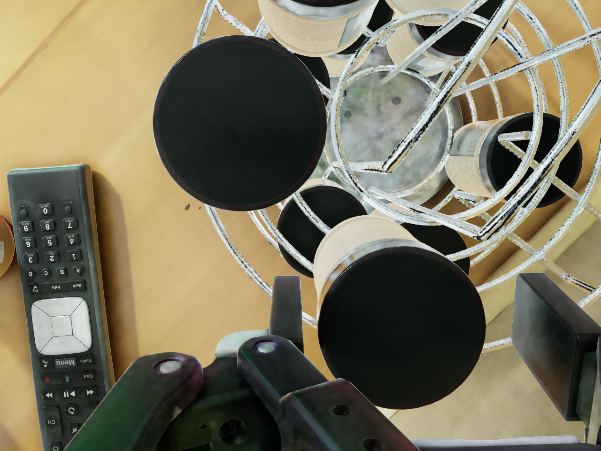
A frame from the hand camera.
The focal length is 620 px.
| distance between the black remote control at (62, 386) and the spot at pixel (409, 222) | 10.5 inches. |
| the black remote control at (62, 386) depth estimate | 15.1 inches. |
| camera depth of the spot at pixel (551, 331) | 5.7 inches. |
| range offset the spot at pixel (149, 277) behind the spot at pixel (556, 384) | 10.2 inches. |
